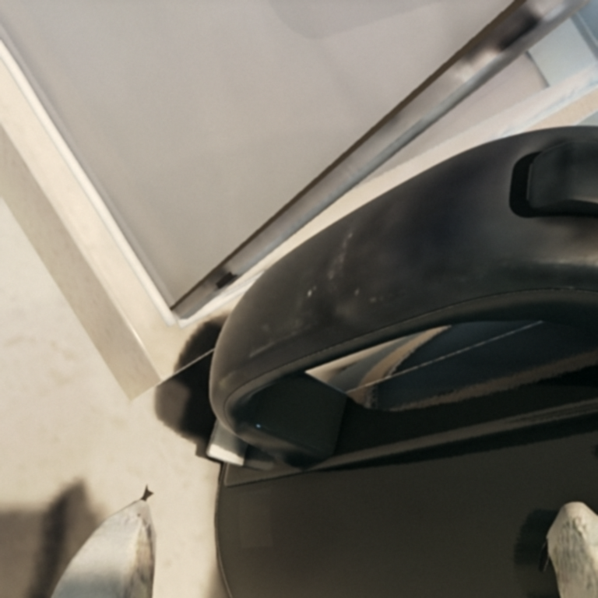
* **true distance point (501, 392) to point (170, 184) (mm):** 121
* **point (133, 568) ↔ point (4, 391) distance (mm):** 184
* **point (4, 391) or point (501, 392) farther away:** point (4, 391)
* **closer to camera (point (133, 568) vs point (429, 538)):** point (133, 568)
* **point (429, 538) → point (188, 236) length (mm):** 118
* **point (188, 236) camera depth (mm):** 223
* **deeper of point (87, 562) and point (170, 184):** point (170, 184)
